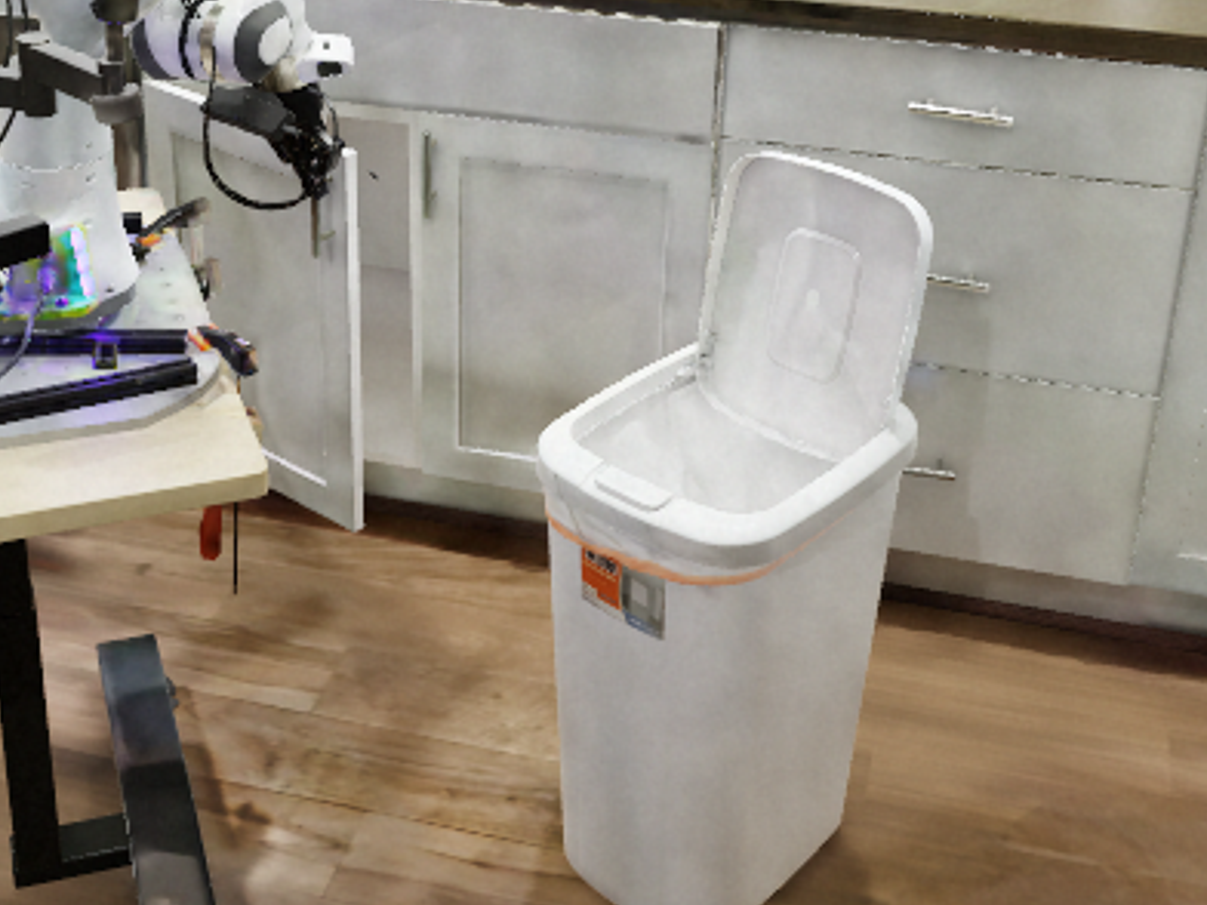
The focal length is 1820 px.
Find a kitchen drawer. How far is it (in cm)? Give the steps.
Pixel: (1045, 112)
Opposite edges: (724, 75), (1206, 129)
Span in pixels = sqrt((1206 - 724)^2 + (129 - 75)^2) = 485 px
True span: about 59.6 cm
Depth = focal length * true span / span in pixels = 1820 * 59.6 / 485 = 223.7 cm
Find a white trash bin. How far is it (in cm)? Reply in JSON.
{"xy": [675, 734], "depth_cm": 194.9}
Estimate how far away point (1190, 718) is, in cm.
244.1
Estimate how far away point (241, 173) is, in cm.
252.5
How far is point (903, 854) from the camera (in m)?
2.207
